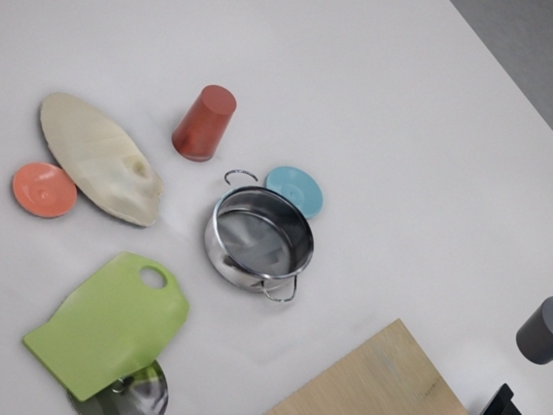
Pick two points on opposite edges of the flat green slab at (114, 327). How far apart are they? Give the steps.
True size ≈ 8.5 cm
Opposite edges: (77, 287), (149, 365)
Size in the image = √((149 - 77)² + (365 - 287)²) = 106 px
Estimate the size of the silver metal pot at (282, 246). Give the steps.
True size ≈ 9.6 cm
Opposite edges: (210, 219), (310, 261)
Size in the image = √((310 - 210)² + (261 - 219)²) = 108 px
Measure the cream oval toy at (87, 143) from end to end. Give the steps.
True size ≈ 14.6 cm
Opposite edges: (44, 99), (157, 217)
Size in the image = √((157 - 44)² + (217 - 99)²) = 163 px
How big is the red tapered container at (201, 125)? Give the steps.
True size ≈ 7.6 cm
Opposite edges: (185, 158), (221, 86)
Size in the image = √((221 - 185)² + (158 - 86)²) = 80 px
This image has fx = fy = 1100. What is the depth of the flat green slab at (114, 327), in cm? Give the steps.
Distance = focal length · true size / size in the image = 1100 · 8.5 / 106 = 88.2 cm
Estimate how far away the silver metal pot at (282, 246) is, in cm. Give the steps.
Distance = focal length · true size / size in the image = 1100 · 9.6 / 108 = 97.8 cm
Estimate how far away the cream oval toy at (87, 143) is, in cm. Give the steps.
Distance = focal length · true size / size in the image = 1100 · 14.6 / 163 = 98.5 cm
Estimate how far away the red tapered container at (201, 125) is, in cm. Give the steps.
Distance = focal length · true size / size in the image = 1100 · 7.6 / 80 = 104.5 cm
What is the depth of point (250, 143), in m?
1.057
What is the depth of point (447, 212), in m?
1.120
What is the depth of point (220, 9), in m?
1.149
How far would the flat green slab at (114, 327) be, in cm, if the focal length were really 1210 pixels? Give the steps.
Distance = focal length · true size / size in the image = 1210 · 8.5 / 106 = 97.0 cm
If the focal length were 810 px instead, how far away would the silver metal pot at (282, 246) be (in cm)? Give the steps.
Distance = focal length · true size / size in the image = 810 · 9.6 / 108 = 72.0 cm
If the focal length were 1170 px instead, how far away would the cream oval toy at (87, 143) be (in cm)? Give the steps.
Distance = focal length · true size / size in the image = 1170 · 14.6 / 163 = 104.8 cm
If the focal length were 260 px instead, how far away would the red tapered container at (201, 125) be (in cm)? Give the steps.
Distance = focal length · true size / size in the image = 260 · 7.6 / 80 = 24.7 cm
